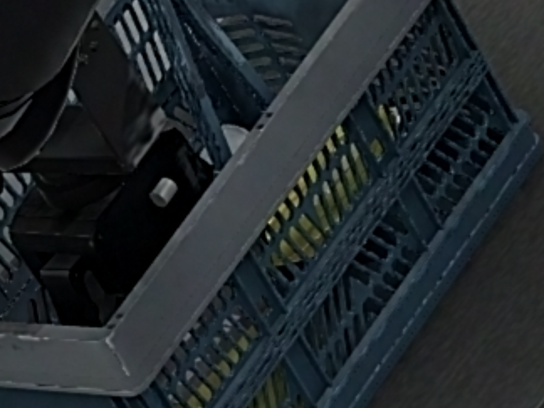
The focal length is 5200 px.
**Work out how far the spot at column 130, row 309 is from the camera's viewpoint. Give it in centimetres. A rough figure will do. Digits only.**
236

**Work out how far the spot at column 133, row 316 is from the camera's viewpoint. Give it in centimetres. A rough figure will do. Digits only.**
236

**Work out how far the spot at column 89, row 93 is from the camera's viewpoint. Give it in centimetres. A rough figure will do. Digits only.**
235

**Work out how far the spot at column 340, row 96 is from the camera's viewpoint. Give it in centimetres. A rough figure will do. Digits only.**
246

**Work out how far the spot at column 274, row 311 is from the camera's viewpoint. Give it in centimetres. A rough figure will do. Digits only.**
244

